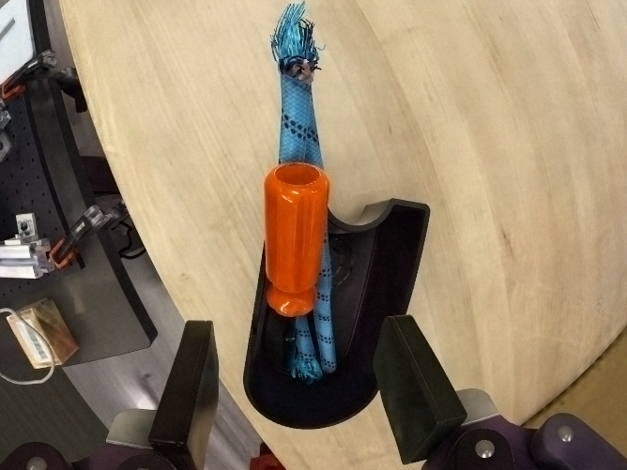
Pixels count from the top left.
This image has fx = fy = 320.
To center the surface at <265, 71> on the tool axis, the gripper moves 12 mm to the left and 82 mm up.
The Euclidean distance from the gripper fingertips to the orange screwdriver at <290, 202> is 60 mm.
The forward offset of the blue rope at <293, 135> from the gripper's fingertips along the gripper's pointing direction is 79 mm.
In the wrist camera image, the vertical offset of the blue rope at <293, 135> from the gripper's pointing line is 46 mm up.
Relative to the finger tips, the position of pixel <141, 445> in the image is lower.
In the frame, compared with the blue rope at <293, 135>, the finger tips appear lower.
